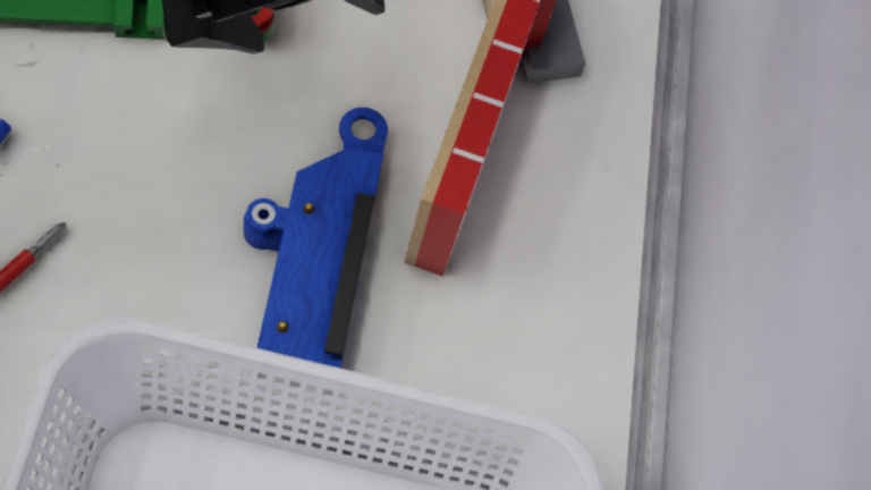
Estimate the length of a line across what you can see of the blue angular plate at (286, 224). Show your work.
Real size ≈ 8.8 cm
Opposite edges: (244, 216), (366, 240)
Size in the image = √((366 - 244)² + (240 - 216)²) = 124 px
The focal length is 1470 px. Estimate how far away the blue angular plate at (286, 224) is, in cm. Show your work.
Distance = focal length · real size / size in the image = 1470 · 8.8 / 124 = 104.3 cm
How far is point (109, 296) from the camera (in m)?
1.022
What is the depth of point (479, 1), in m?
1.155
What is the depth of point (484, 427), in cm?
91.8
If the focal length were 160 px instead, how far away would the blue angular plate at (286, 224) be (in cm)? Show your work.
Distance = focal length · real size / size in the image = 160 · 8.8 / 124 = 11.4 cm
